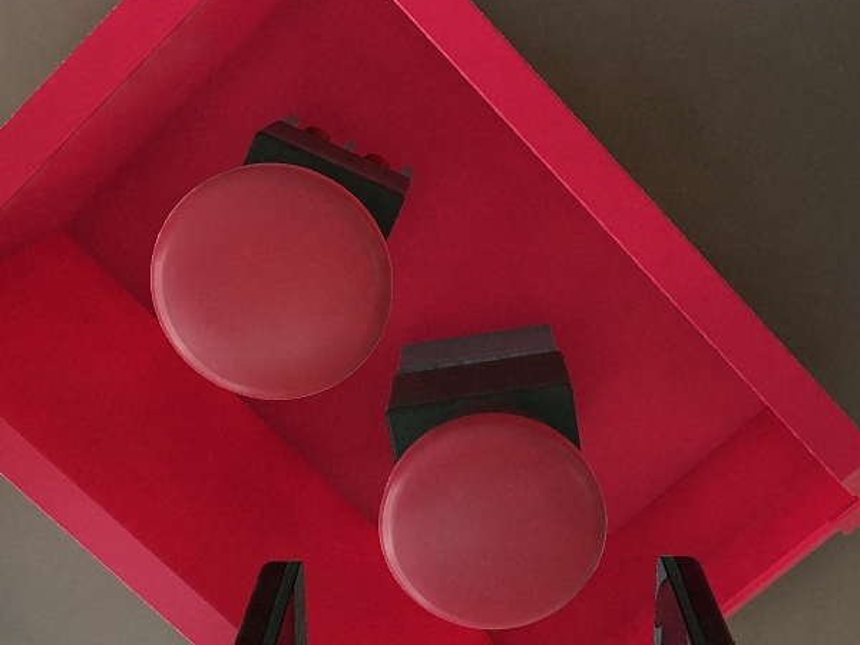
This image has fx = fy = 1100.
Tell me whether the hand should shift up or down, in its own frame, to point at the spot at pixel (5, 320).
Move the gripper up.
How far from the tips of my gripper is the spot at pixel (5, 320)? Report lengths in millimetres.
roughly 102 mm
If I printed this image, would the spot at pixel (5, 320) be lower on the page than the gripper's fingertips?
No.
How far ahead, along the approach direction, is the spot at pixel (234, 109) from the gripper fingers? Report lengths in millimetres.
Approximately 84 mm.
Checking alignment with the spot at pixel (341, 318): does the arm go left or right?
Hmm, left.
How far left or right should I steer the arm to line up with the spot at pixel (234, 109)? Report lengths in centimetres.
Probably 5.3 cm left.
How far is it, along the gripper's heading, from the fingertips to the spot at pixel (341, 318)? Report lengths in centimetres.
Roughly 1.2 cm.
